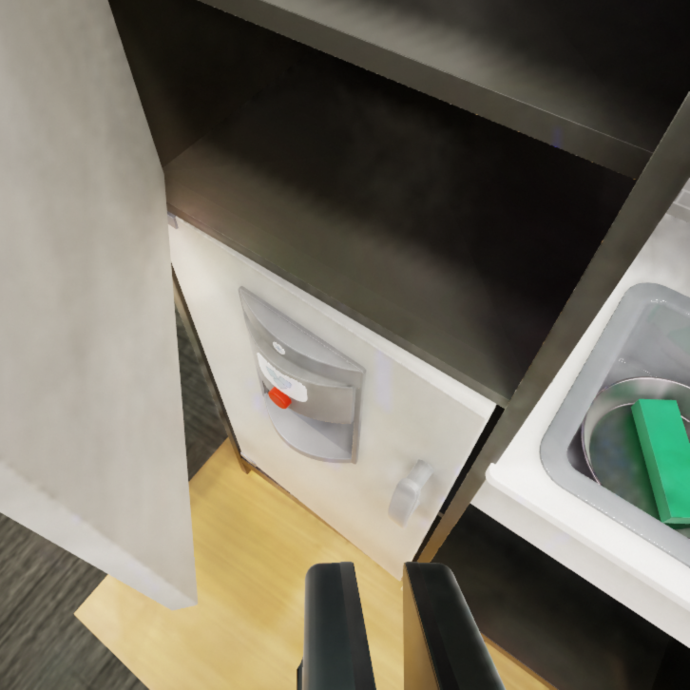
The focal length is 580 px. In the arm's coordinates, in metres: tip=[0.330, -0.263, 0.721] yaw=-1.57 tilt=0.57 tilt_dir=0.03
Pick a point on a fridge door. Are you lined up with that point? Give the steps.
Fridge door: pixel (324, 411)
Going straight down, the gripper lands: below the picture
Error right in the picture ≈ -0.013 m
Error up in the picture ≈ 0.172 m
Picture right, in the arm's axes = (cos(yaw), sin(yaw)) = (cos(-1.57), sin(-1.57)) = (0.001, -1.000)
Picture up, in the arm's axes = (-sin(yaw), cos(yaw)) = (1.000, 0.001)
Move = error right × picture right + error up × picture up = -0.013 × (0.001, -1.000) + 0.172 × (1.000, 0.001) = (0.172, 0.013) m
Target = tip + move = (0.330, -0.263) + (0.172, 0.013) = (0.502, -0.250) m
Distance to move = √(0.172² + 0.013²) = 0.172 m
Lined up (within 0.02 m)? 0.172 ≥ 0.02, so no
